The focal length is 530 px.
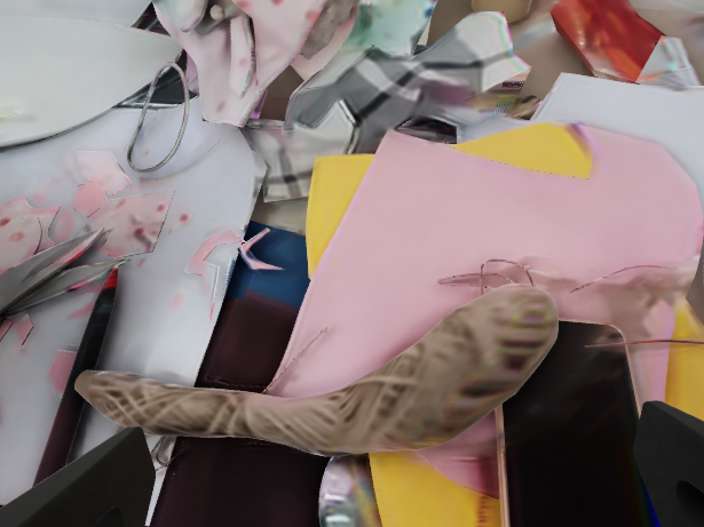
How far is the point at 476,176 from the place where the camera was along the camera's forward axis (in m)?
0.373

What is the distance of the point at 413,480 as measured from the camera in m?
0.257

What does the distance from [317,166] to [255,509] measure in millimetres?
214

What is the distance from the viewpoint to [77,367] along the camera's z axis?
297 millimetres

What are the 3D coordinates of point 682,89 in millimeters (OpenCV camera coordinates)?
(257, -135, 405)

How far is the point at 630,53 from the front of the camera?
18.49 inches

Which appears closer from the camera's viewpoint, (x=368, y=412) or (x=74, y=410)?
(x=368, y=412)

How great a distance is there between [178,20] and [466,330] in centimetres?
28.1

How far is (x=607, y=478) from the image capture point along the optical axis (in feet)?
0.854

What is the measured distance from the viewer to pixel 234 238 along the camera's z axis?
14.03 inches

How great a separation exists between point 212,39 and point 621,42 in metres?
0.358

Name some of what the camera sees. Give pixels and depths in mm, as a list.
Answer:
- white sheet (159,290): 338 mm
- grey checked cloth (366,104): 387 mm
- pink spiky cutout (1,233): 367 mm

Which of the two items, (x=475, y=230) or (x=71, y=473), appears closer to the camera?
(x=71, y=473)

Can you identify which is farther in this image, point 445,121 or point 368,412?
point 445,121

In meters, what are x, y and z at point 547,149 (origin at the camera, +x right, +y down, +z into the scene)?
(0.143, -0.084, 0.384)

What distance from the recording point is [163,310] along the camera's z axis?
0.330 meters

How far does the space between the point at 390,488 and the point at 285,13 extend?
0.305 meters

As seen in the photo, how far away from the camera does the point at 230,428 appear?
0.861 feet
